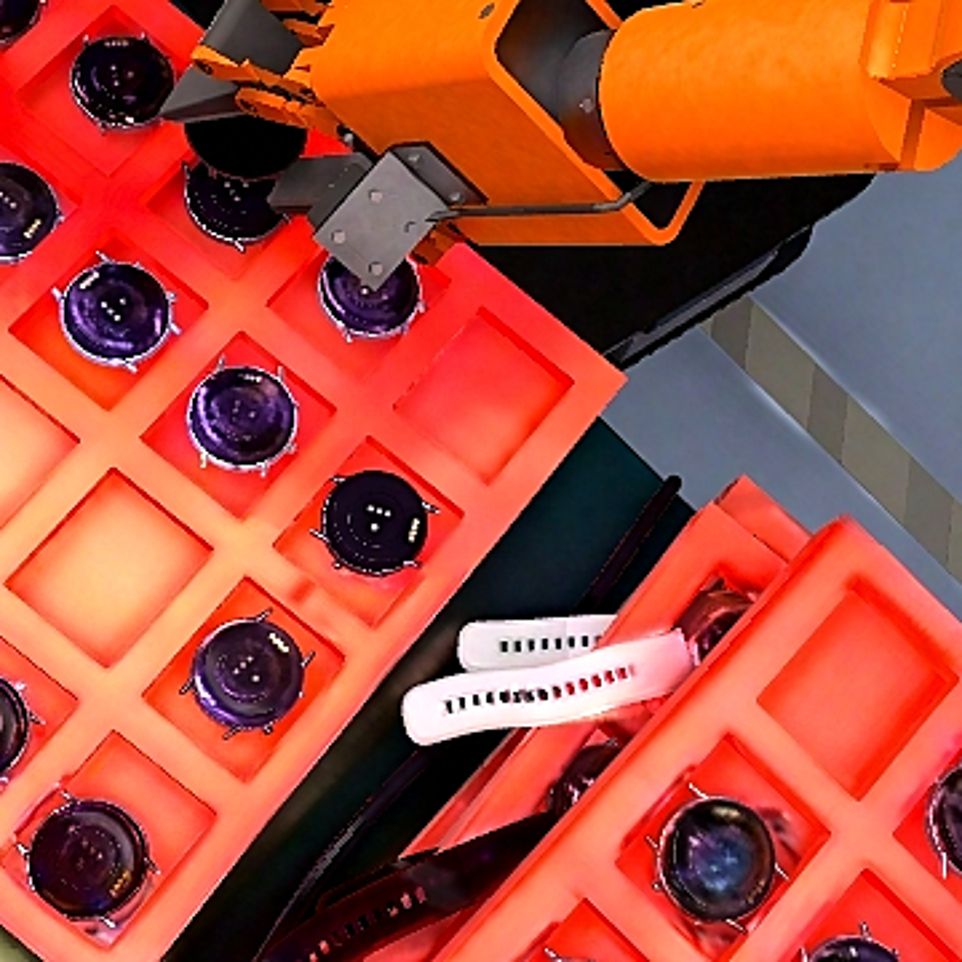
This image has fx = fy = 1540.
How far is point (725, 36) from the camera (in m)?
0.346
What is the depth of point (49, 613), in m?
0.599
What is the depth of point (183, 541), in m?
0.617
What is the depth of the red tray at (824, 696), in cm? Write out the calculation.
True size ~ 14.4 cm
Edges: (869, 534), (869, 932)
Size in the image = 932 - 534 = 398 px
Depth = focal length * true size / size in the image = 1540 * 14.4 / 398 = 55.7 cm
